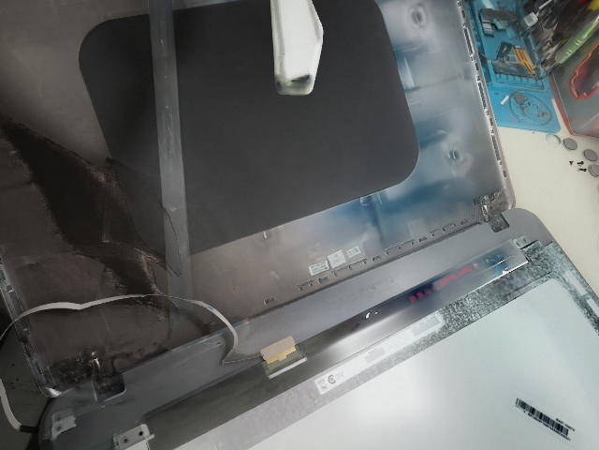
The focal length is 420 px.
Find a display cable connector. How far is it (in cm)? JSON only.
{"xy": [282, 345], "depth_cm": 26.5}
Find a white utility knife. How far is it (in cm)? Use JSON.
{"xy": [299, 70], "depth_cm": 15.7}
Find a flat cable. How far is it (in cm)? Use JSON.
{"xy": [45, 307], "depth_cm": 23.9}
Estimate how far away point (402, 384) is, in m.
0.266
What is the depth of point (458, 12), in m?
0.348
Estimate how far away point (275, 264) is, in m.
0.295
